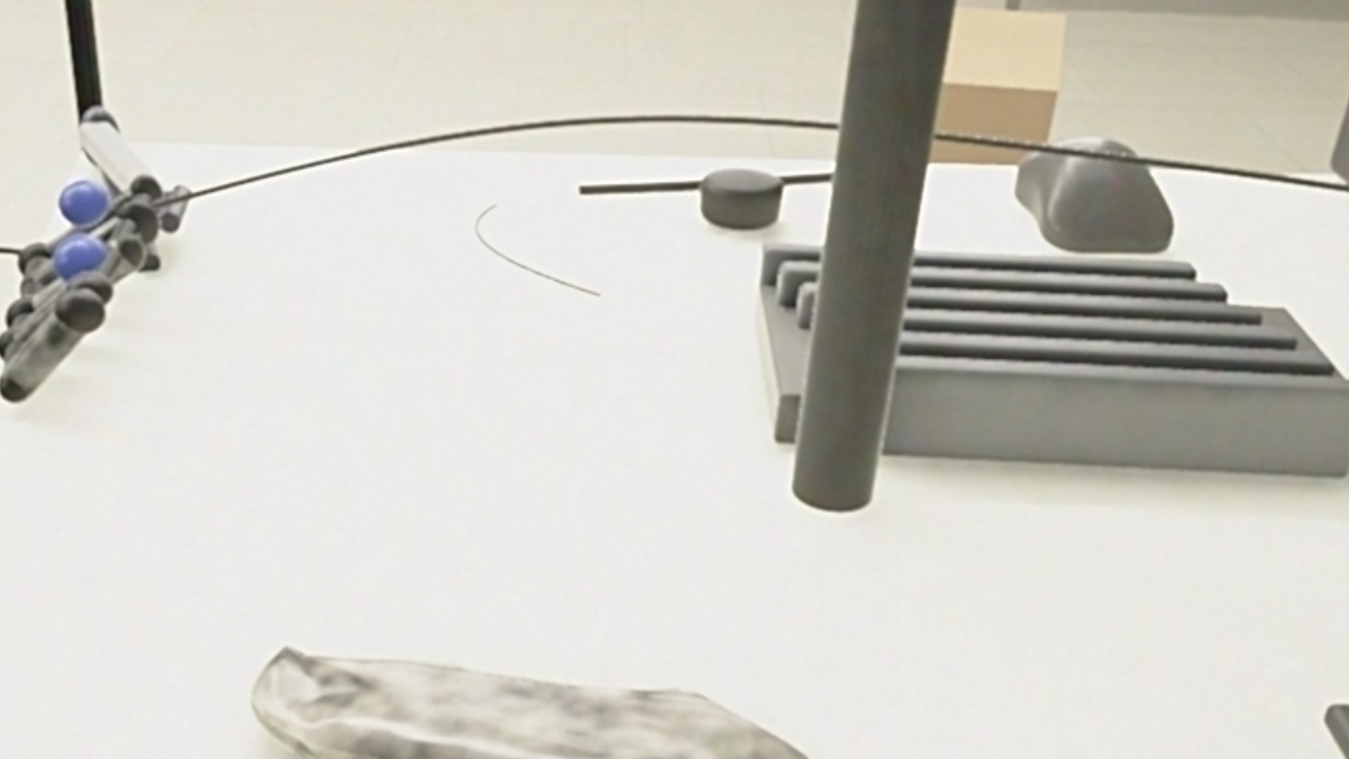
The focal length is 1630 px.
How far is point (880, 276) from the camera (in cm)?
49.5
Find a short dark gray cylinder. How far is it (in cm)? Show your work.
Location: (732, 185)
Edges: (699, 198), (784, 198)
Span in the image = 784 - 699 = 85 px
Physical span ≈ 3.9 cm
Depth = focal length × physical span / span in the image = 1630 × 3.9 / 85 = 74.8 cm
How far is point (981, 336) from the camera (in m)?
0.58
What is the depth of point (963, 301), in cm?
60.5
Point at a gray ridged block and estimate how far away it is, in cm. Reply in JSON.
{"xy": [1006, 352], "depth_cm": 57.0}
